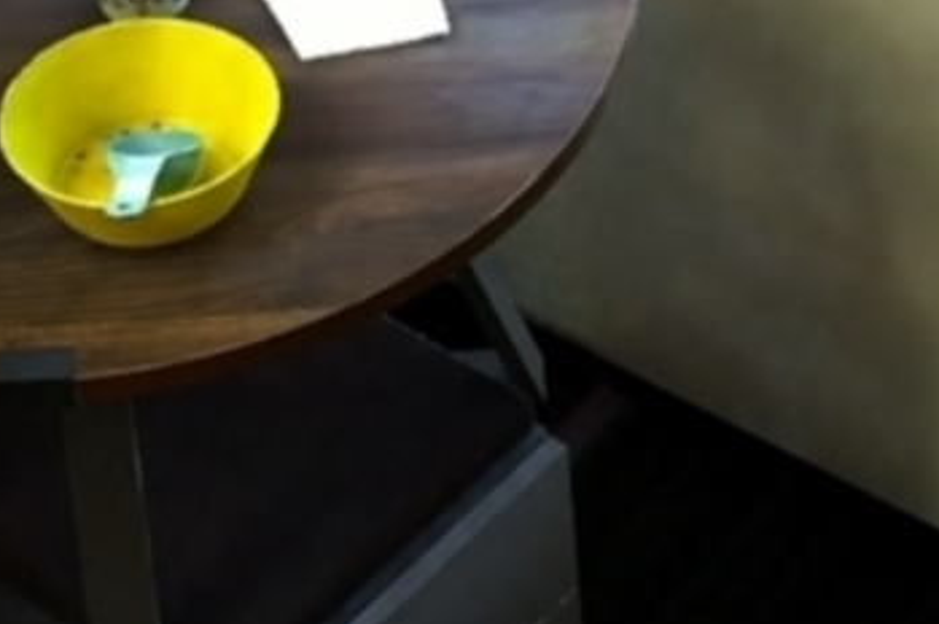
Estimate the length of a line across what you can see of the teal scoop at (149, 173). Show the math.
Physical size ≈ 5.4 cm
Opposite edges: (110, 173), (198, 173)
Apparent size = 198 - 110 = 88 px
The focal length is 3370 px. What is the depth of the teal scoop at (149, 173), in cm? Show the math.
Depth = focal length * physical size / apparent size = 3370 * 5.4 / 88 = 206.8 cm
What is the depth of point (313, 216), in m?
2.112
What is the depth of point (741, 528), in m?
3.251
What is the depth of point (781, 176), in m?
3.012
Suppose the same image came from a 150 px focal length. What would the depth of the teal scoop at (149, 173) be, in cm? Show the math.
Depth = focal length * physical size / apparent size = 150 * 5.4 / 88 = 9.2 cm
